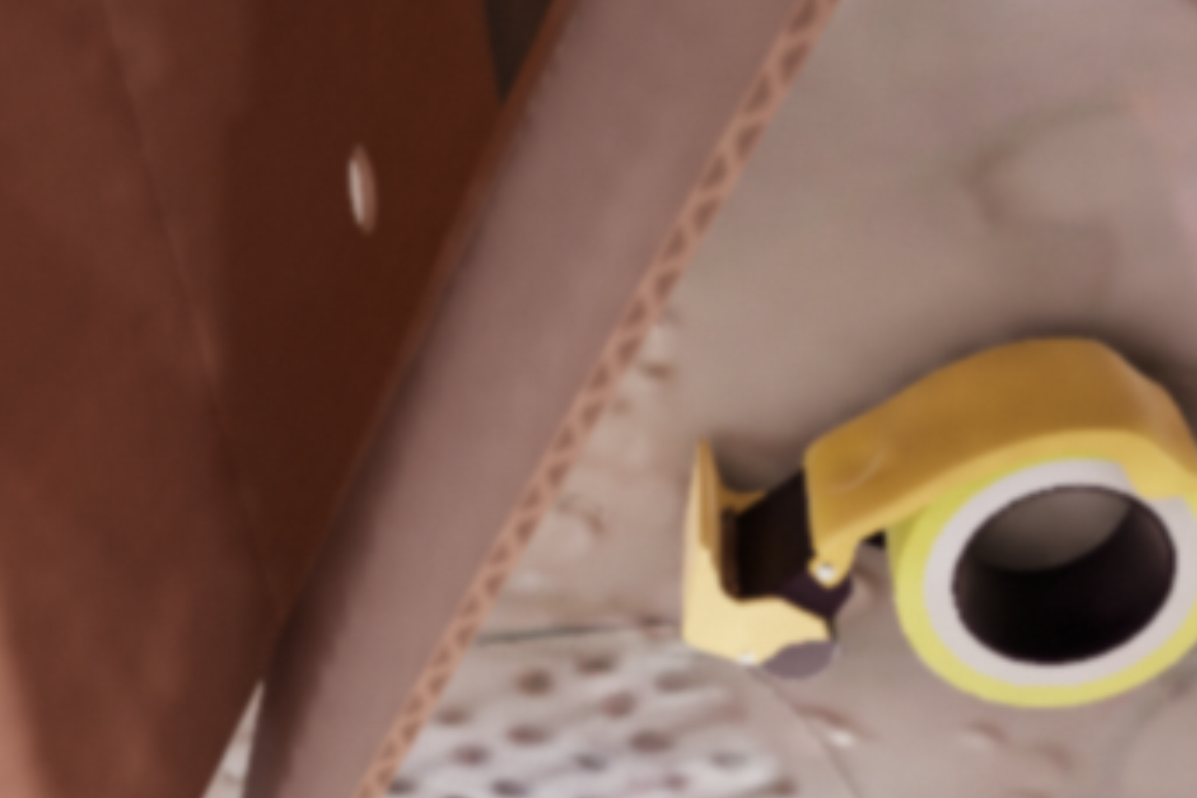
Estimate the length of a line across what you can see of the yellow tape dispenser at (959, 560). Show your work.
Real span: about 10.6 cm
Opposite edges: (959, 360), (959, 686)
Span in pixels = 686 - 360 = 326 px
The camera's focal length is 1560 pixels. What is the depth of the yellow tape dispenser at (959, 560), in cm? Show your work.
Depth = focal length * real span / span in pixels = 1560 * 10.6 / 326 = 50.7 cm
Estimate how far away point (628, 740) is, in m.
0.596
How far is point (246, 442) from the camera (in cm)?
24.0
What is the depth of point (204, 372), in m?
0.224
